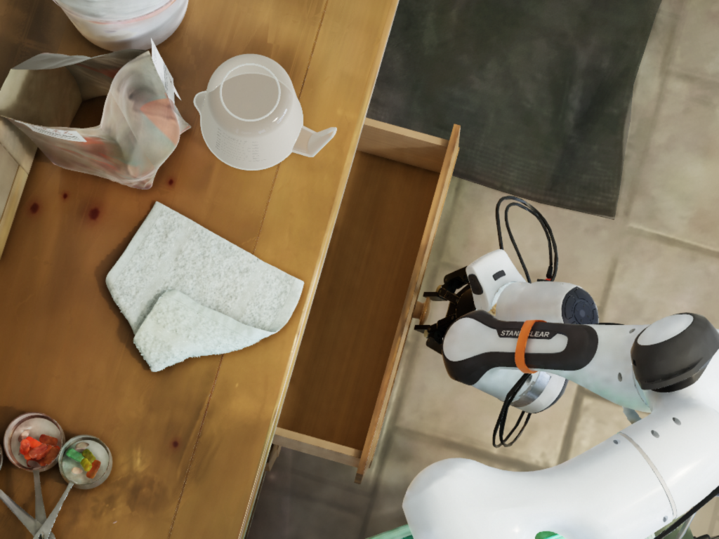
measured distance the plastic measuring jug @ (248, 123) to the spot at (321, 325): 0.62 m.
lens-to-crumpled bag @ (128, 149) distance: 1.98 m.
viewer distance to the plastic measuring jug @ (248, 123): 2.02 m.
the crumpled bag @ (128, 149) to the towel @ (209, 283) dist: 0.22 m.
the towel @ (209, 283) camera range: 2.10 m.
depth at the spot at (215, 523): 2.05 m.
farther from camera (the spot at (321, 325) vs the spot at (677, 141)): The spot at (677, 141).
